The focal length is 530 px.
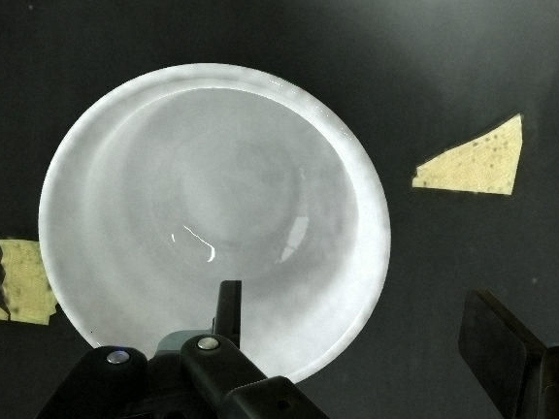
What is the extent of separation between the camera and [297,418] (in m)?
0.085

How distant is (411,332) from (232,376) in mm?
202

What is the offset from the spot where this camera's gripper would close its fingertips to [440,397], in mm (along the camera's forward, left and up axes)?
(126, -67, -74)

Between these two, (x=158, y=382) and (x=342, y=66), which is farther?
(x=342, y=66)

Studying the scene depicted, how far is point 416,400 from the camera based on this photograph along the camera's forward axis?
29.7 cm

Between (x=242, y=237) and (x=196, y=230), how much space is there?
0.023 metres

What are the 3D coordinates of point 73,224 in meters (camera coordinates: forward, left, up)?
(0.191, 0.074, -0.005)

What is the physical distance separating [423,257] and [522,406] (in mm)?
147

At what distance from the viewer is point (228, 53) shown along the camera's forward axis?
0.248 meters

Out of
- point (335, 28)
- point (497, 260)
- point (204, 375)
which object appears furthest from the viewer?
point (497, 260)

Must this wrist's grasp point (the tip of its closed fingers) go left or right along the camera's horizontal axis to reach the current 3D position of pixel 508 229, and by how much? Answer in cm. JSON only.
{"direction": "right", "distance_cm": 9.2}

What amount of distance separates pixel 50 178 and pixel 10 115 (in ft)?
0.359

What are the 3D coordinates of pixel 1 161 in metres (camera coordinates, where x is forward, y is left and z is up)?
(0.266, 0.140, 0.024)

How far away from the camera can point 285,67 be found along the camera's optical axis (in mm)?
249

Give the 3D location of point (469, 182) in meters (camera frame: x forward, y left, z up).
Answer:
(0.262, -0.092, 0.013)

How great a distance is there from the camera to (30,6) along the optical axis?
245mm

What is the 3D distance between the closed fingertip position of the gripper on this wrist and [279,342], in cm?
5.1

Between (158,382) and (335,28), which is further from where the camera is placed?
(335,28)

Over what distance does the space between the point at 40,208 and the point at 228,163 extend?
100 millimetres

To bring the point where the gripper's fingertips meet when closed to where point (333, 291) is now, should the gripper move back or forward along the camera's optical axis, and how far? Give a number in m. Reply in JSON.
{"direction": "forward", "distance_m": 0.046}

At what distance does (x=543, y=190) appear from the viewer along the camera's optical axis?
26.2 cm

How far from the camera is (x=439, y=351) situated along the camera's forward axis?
28.8 cm

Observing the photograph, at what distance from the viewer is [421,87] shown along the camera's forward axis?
250mm

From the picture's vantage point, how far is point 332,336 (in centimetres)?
19.1

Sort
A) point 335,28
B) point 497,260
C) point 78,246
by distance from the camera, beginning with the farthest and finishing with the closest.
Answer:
point 497,260 → point 335,28 → point 78,246

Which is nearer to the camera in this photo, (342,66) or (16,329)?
(342,66)

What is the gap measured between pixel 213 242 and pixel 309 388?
0.331 feet
